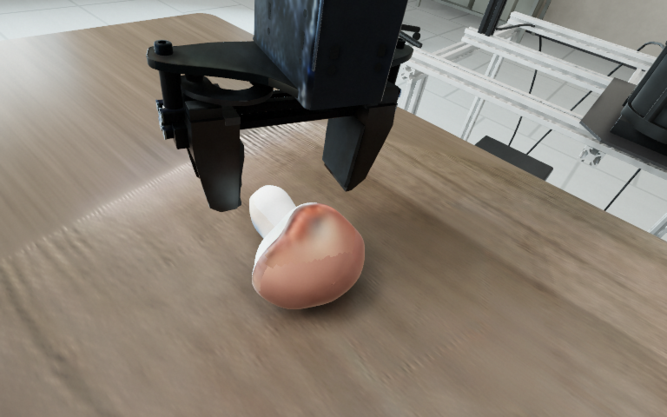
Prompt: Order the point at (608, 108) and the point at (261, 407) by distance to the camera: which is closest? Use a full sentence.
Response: In the comparison between the point at (608, 108) and the point at (261, 407), the closer to the camera is the point at (261, 407).

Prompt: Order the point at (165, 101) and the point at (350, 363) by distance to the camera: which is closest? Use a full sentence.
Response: In the comparison between the point at (165, 101) and the point at (350, 363), the closer to the camera is the point at (165, 101).

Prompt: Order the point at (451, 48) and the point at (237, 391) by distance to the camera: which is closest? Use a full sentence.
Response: In the comparison between the point at (451, 48) and the point at (237, 391), the closer to the camera is the point at (237, 391).

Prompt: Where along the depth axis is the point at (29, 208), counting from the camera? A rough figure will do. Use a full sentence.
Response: The distance between the lens and the point at (29, 208) is 8 in.

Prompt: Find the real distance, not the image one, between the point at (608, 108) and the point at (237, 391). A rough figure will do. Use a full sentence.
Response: The segment joining the point at (608, 108) and the point at (237, 391) has a length of 19 in.

